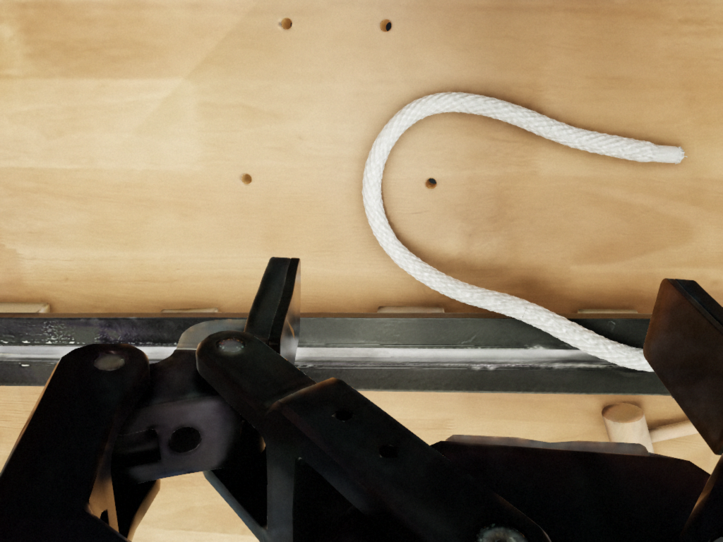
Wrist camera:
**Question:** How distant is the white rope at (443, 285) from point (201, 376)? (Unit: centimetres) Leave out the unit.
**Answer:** 44.4

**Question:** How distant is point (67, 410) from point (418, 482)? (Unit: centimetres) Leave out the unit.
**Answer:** 5.0

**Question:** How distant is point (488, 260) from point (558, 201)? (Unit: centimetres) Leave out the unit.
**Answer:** 7.6

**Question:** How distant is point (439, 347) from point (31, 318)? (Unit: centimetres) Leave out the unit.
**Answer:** 35.4

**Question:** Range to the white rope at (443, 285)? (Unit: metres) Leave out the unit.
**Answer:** 0.547

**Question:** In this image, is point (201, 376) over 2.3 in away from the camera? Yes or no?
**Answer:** Yes

